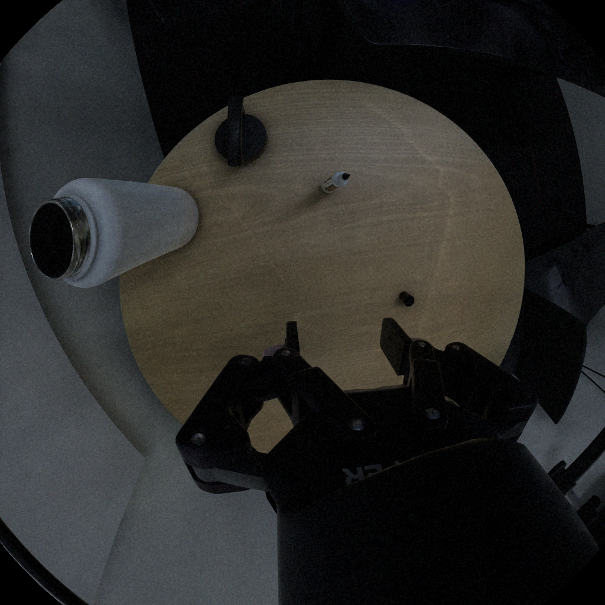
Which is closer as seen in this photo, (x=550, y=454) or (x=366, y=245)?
(x=366, y=245)

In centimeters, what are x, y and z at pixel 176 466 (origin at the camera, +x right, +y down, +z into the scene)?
(-25.7, 33.4, 42.8)

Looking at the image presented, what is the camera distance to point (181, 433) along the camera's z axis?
72 mm

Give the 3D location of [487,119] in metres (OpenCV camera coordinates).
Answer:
(0.896, -0.884, 0.848)

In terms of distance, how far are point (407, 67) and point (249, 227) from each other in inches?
44.98

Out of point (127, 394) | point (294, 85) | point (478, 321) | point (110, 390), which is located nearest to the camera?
point (294, 85)

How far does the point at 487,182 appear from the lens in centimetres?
33.7

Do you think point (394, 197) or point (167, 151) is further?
point (167, 151)

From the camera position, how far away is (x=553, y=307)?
0.534 meters

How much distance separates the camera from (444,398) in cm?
8.0

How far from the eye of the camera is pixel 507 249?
0.379 metres

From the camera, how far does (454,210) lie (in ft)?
1.160

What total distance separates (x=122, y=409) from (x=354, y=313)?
431 millimetres

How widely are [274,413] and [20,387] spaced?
0.415 meters

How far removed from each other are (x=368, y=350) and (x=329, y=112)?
0.371 metres

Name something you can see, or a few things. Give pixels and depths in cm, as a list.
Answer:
- whiteboard marker [332,180]: 25.4 cm
- white water bottle [61,231]: 16.5 cm
- black bottle cap [244,135]: 28.7 cm

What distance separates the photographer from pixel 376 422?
81 millimetres

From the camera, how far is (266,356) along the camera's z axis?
13.0 cm
